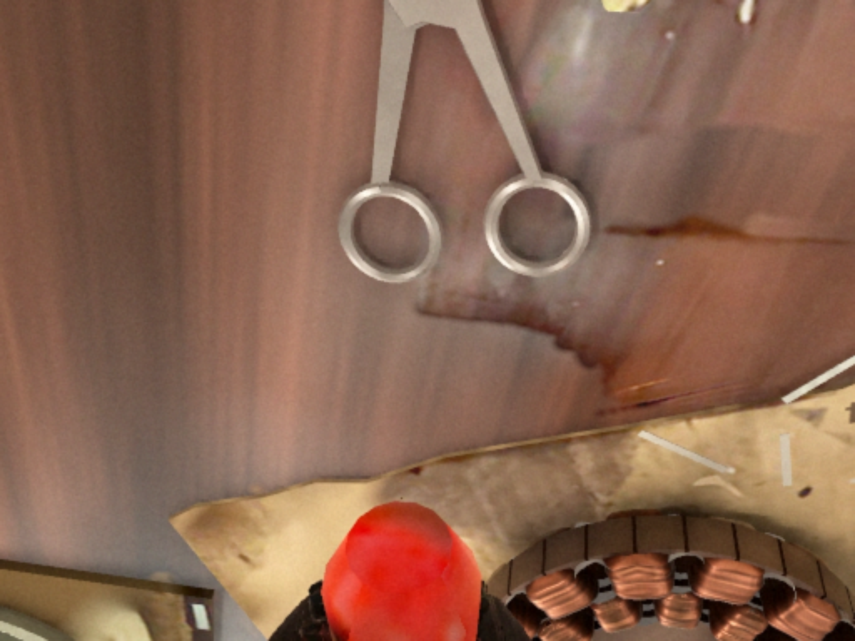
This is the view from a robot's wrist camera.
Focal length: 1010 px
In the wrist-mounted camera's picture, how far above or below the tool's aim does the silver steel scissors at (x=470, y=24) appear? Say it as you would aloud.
Up by three centimetres.
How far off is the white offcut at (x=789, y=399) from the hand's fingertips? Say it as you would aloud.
Twenty centimetres.
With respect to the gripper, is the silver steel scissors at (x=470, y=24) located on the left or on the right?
Right.
